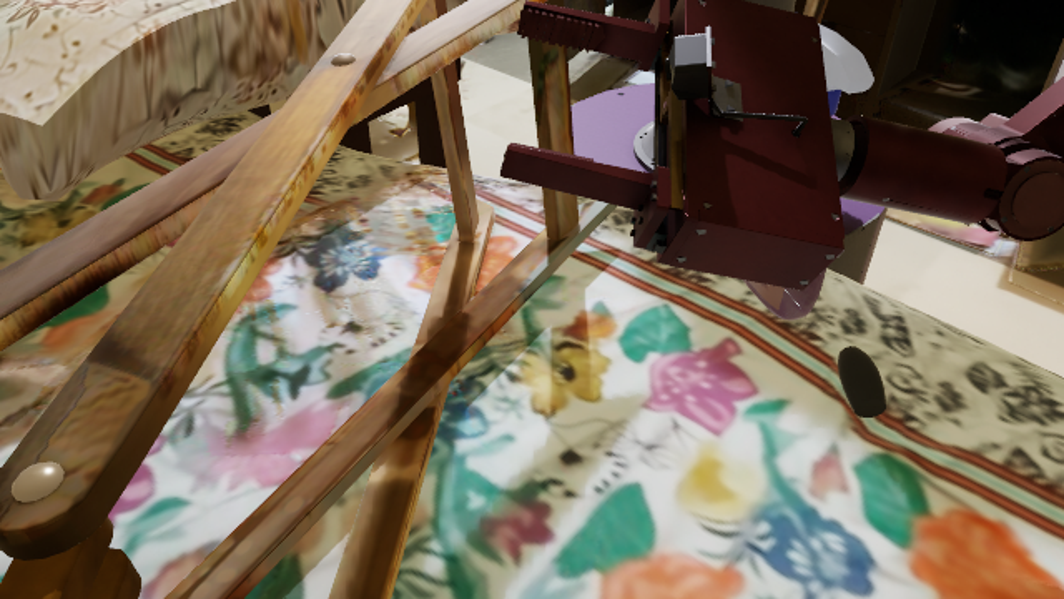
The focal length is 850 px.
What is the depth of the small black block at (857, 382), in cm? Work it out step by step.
True size ≈ 3.1 cm
Edge pixels: (842, 387), (880, 375)
Size in pixels = √((880 − 842)² + (387 − 375)²) = 40 px
Depth = focal length × true size ÷ size in pixels = 850 × 3.1 ÷ 40 = 65.9 cm
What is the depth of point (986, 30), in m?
1.991
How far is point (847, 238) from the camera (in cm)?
119.5
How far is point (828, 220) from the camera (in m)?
0.425
